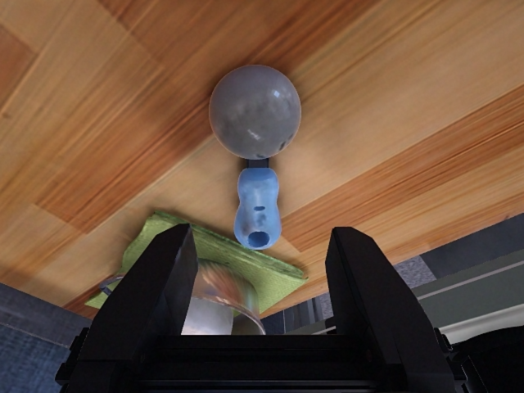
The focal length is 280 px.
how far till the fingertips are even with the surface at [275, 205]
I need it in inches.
1.1 inches.
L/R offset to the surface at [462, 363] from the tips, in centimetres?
Right by 18.0 centimetres.
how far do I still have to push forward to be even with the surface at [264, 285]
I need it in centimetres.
3.4 centimetres.
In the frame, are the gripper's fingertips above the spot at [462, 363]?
Yep.
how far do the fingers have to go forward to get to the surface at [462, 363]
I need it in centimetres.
3.3 centimetres.
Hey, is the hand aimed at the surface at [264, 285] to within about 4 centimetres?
Nope.
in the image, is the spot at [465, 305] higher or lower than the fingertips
Lower.
